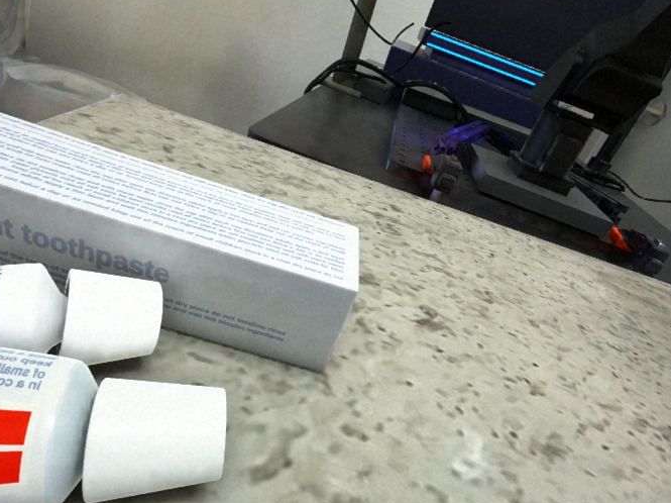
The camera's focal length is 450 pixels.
Does pixel column 188, row 313 sit beyond the 8 centimetres mark from the camera? Write 1 for yes and 0 for no.
Answer: 1
pixel column 418, row 89 or pixel column 89, row 338 nearer to camera
Answer: pixel column 89, row 338
From the camera, how far is pixel column 1, row 283? Roughly is fine. Write numbers in words.
Answer: eight centimetres
Give me the depth of pixel column 171, row 340. Roughly is fine. Write numbers in words.
Answer: eleven centimetres
Compute the depth of pixel column 328, row 368 in camera coordinates. Roughly is fine. Write numbers in words.
Answer: twelve centimetres
Is pixel column 437, row 307 more distant from the camera than 10 centimetres? Write 1 for yes and 0 for no.
Answer: 1
